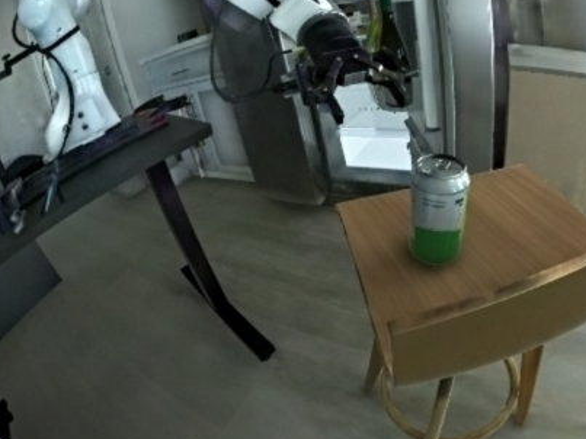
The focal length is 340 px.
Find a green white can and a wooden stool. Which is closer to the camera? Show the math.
Green white can: pixel (447, 183), depth: about 32.4 cm
Wooden stool: pixel (479, 313), depth: about 18.5 cm
Depths: 18.5 < 32.4
Closer to the camera: wooden stool
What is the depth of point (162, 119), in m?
0.668
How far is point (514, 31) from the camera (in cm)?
132.0
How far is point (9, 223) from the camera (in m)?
0.373
